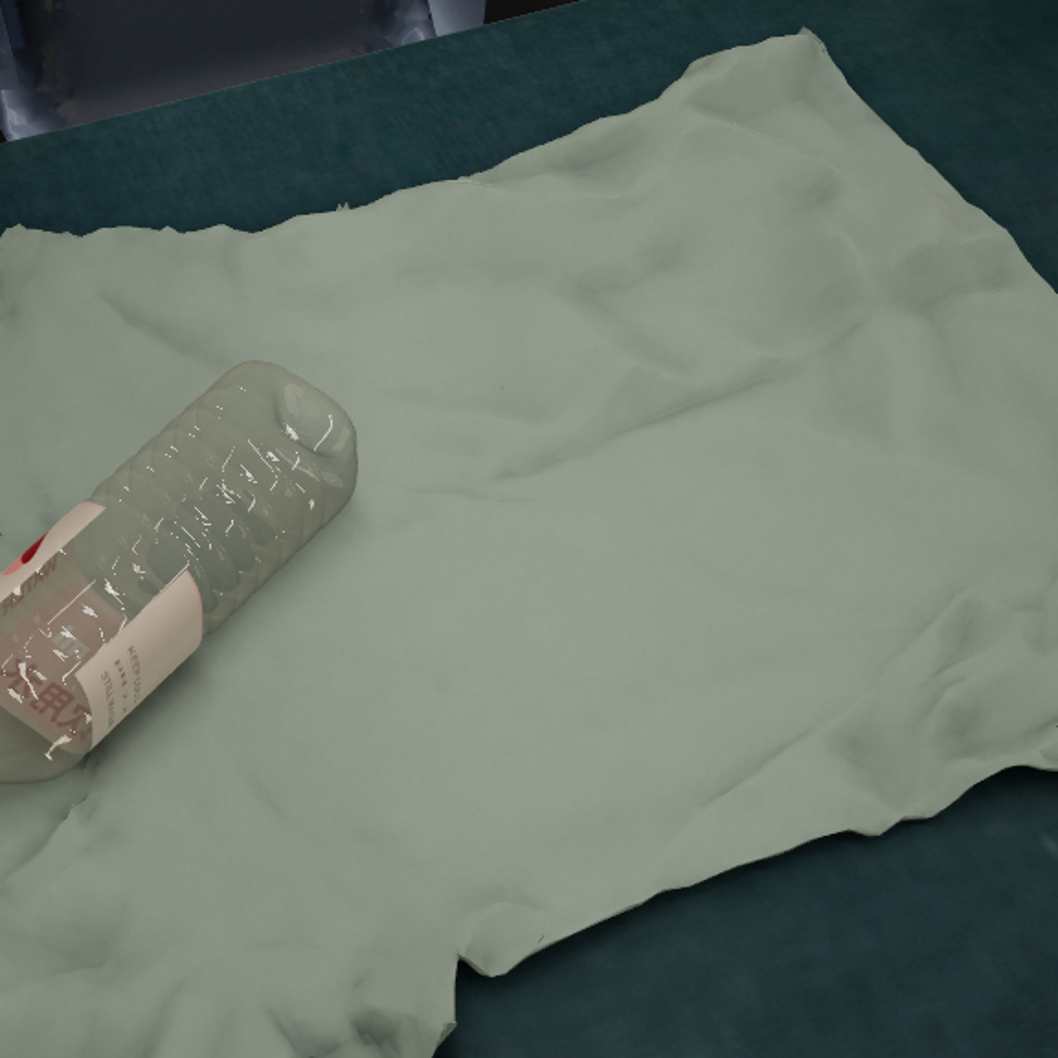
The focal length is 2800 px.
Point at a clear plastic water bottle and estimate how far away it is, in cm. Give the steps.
Location: (81, 627)
Endpoints: (63, 517), (192, 653)
Size in pixels = √((192 - 63)² + (653 - 517)²) = 187 px
True size ≈ 6.8 cm
Distance = focal length × true size / size in pixels = 2800 × 6.8 / 187 = 101.8 cm
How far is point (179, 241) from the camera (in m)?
1.16
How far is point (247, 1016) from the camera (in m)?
0.94
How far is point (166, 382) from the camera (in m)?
1.12
